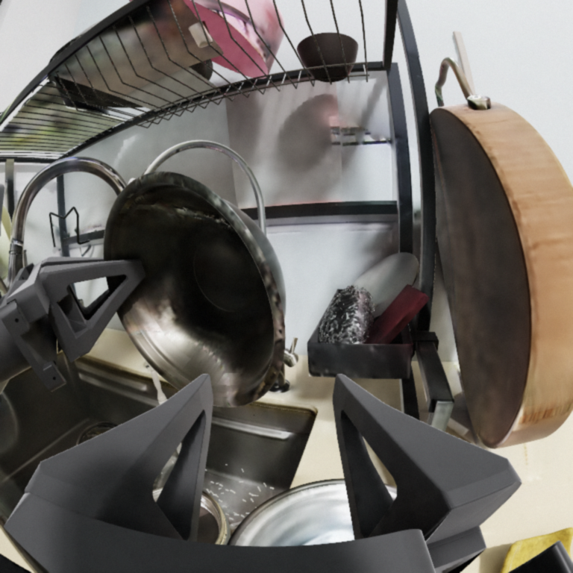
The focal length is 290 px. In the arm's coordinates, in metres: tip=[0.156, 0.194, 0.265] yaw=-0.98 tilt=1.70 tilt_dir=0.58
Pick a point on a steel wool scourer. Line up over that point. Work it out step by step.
Steel wool scourer: at (345, 312)
Spot straight below the gripper: (292, 559)
Offset right in the picture ≈ 0.069 m
Offset up in the picture ≈ 0.162 m
Picture right, in the arm's axes = (cos(yaw), sin(yaw)) = (cos(-0.98), sin(-0.98)) = (0.557, -0.830)
Picture up, in the arm's axes = (-sin(yaw), cos(yaw)) = (0.830, 0.557)
Move = offset right * picture right + offset up * picture up = 0.069 * (0.557, -0.830) + 0.162 * (0.830, 0.557) = (0.173, 0.033) m
Target = tip + move = (0.156, 0.194) + (0.173, 0.033) = (0.329, 0.227) m
Distance to move = sqrt(0.173^2 + 0.033^2) = 0.176 m
Lined up before moving (within 0.02 m)? 0.176 >= 0.02, so no
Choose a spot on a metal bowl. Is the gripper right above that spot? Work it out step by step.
Metal bowl: at (194, 310)
Spot straight below the gripper: (292, 559)
Offset right in the picture ≈ -0.065 m
Offset up in the picture ≈ 0.126 m
Picture right, in the arm's axes = (cos(yaw), sin(yaw)) = (cos(-0.98), sin(-0.98)) = (0.557, -0.830)
Picture up, in the arm's axes = (-sin(yaw), cos(yaw)) = (0.830, 0.557)
Move = offset right * picture right + offset up * picture up = -0.065 * (0.557, -0.830) + 0.126 * (0.830, 0.557) = (0.068, 0.124) m
Target = tip + move = (0.156, 0.194) + (0.068, 0.124) = (0.224, 0.318) m
Distance to move = sqrt(0.068^2 + 0.124^2) = 0.141 m
Lined up (within 0.02 m)? 0.141 >= 0.02, so no
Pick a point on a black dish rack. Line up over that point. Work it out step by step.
Black dish rack: at (427, 274)
Spot straight below the gripper: (292, 559)
Offset right in the picture ≈ 0.145 m
Offset up in the picture ≈ 0.140 m
Picture right, in the arm's axes = (cos(yaw), sin(yaw)) = (cos(-0.98), sin(-0.98)) = (0.557, -0.830)
Picture up, in the arm's axes = (-sin(yaw), cos(yaw)) = (0.830, 0.557)
Move = offset right * picture right + offset up * picture up = 0.145 * (0.557, -0.830) + 0.140 * (0.830, 0.557) = (0.197, -0.042) m
Target = tip + move = (0.156, 0.194) + (0.197, -0.042) = (0.353, 0.152) m
Distance to move = sqrt(0.197^2 + (-0.042)^2) = 0.201 m
Lined up before moving (within 0.02 m)? 0.201 >= 0.02, so no
